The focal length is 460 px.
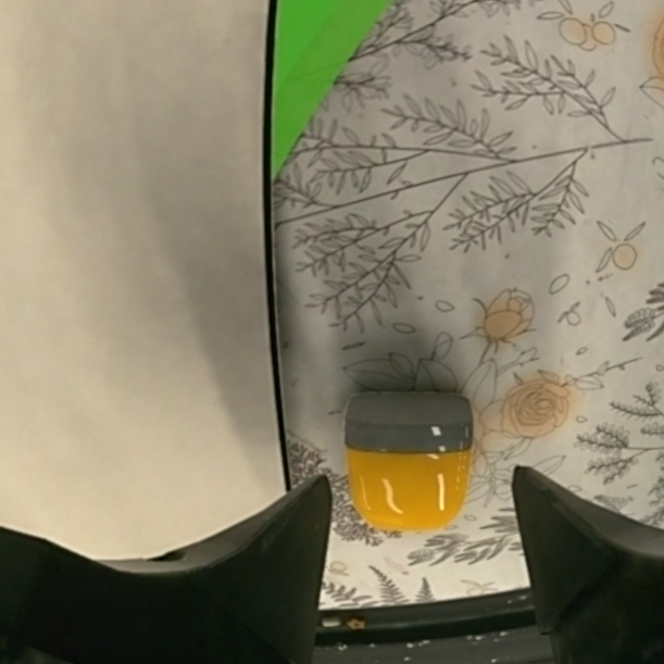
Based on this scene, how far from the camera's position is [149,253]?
144 mm

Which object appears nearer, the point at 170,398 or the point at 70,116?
the point at 70,116

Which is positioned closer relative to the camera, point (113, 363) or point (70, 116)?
point (70, 116)

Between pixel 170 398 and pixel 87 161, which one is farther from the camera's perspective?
pixel 170 398

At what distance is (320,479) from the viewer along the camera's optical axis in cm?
13.6

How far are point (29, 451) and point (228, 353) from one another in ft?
0.423

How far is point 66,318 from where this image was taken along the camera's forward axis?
0.157 metres

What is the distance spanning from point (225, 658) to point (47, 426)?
0.518 ft

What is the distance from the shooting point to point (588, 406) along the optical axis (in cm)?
15.3

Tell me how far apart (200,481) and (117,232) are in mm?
104

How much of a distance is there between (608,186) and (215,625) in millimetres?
158

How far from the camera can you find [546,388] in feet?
0.504

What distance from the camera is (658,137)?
11.3 cm

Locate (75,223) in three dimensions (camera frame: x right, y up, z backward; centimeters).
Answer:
(-9.1, 3.8, -14.2)

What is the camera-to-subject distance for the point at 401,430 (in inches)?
5.64

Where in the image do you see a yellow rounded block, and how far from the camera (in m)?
(381, 477), 0.151 m

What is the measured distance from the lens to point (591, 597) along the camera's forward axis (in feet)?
0.233

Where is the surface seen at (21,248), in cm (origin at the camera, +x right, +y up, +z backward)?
(-12.0, 3.3, -14.7)
